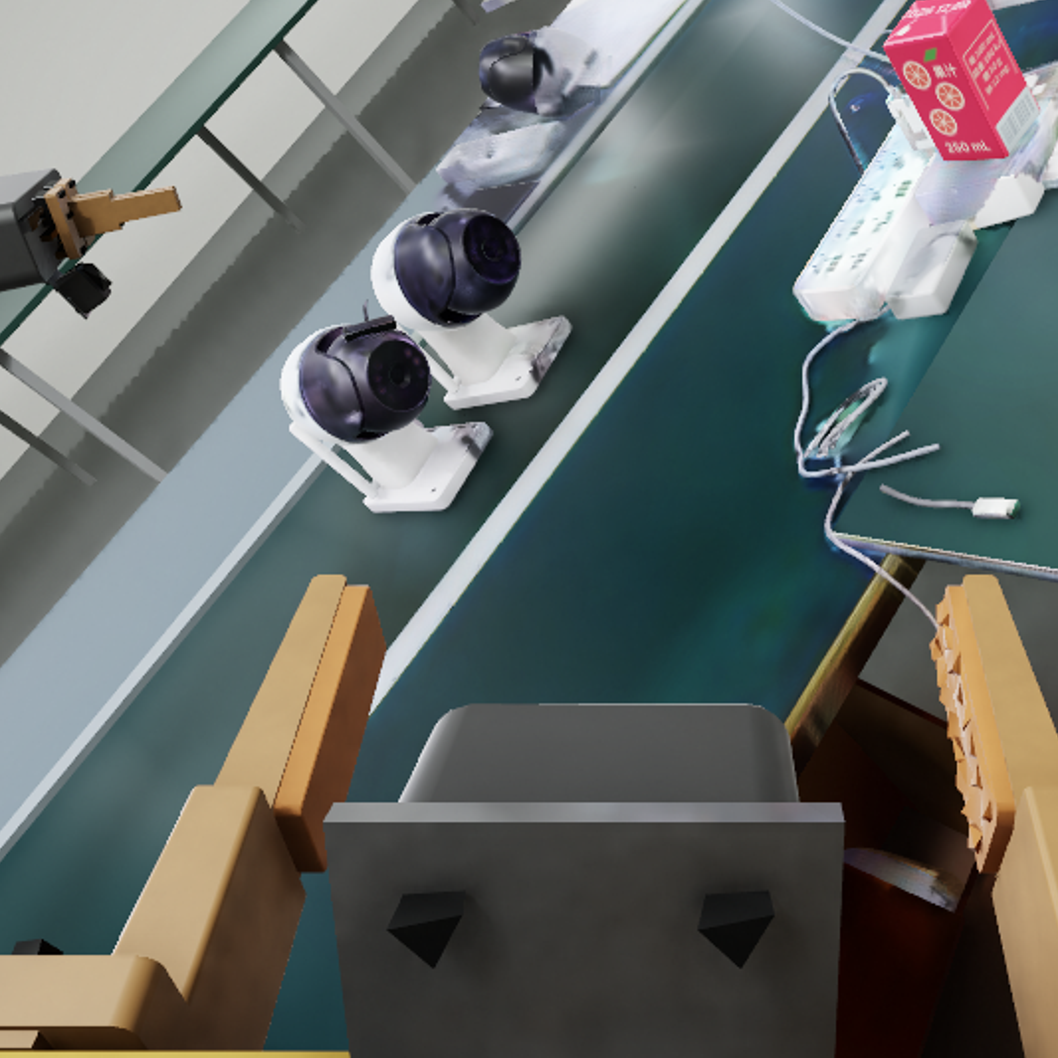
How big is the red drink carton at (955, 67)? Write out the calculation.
True size ≈ 12.8 cm
Opposite edges: (922, 0), (1001, 158)
Apparent size = √((1001 − 922)² + (158 − 0)²) = 177 px
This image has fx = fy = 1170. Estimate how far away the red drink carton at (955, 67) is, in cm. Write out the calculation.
Distance = focal length × true size ÷ apparent size = 1170 × 12.8 ÷ 177 = 84.6 cm
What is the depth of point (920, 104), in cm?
88.8
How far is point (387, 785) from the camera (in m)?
0.94
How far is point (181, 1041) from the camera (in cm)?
10.2
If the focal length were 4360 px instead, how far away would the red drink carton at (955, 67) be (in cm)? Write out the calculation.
Distance = focal length × true size ÷ apparent size = 4360 × 12.8 ÷ 177 = 315.3 cm
